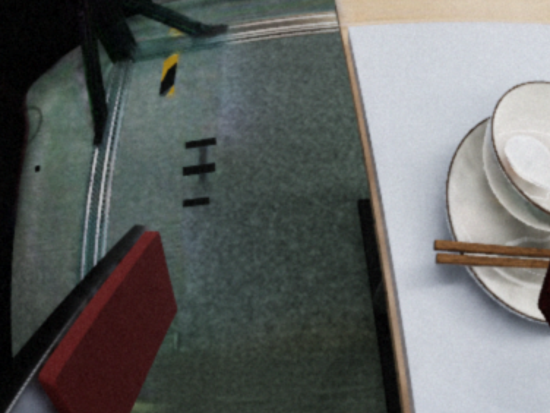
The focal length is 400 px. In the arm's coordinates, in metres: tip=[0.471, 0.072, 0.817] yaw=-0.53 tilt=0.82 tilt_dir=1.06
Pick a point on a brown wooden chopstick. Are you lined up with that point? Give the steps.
Brown wooden chopstick: at (492, 261)
Spot straight below the gripper: (341, 355)
Offset right in the image ≈ 0.099 m
Offset up in the image ≈ 0.044 m
Image right, in the arm's axes = (cos(yaw), sin(yaw)) = (cos(-0.53), sin(-0.53)) = (0.863, -0.506)
Image up, in the arm's axes = (-sin(yaw), cos(yaw)) = (0.506, 0.863)
Move = offset right · image right + offset up · image up = 0.099 · (0.863, -0.506) + 0.044 · (0.506, 0.863) = (0.108, -0.012) m
Target = tip + move = (0.471, 0.072) + (0.108, -0.012) = (0.579, 0.060) m
Distance to move = √(0.108² + (-0.012)²) = 0.109 m
Lined up (within 0.02 m)? 0.109 ≥ 0.02, so no
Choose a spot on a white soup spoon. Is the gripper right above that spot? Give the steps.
White soup spoon: at (544, 170)
Spot straight below the gripper: (341, 355)
Offset right in the image ≈ 0.162 m
Offset up in the image ≈ 0.118 m
Image right, in the arm's axes = (cos(yaw), sin(yaw)) = (cos(-0.53), sin(-0.53)) = (0.863, -0.506)
Image up, in the arm's axes = (-sin(yaw), cos(yaw)) = (0.506, 0.863)
Move = offset right · image right + offset up · image up = 0.162 · (0.863, -0.506) + 0.118 · (0.506, 0.863) = (0.200, 0.020) m
Target = tip + move = (0.471, 0.072) + (0.200, 0.020) = (0.671, 0.092) m
Distance to move = √(0.200² + 0.020²) = 0.201 m
Lined up (within 0.02 m)? 0.201 ≥ 0.02, so no
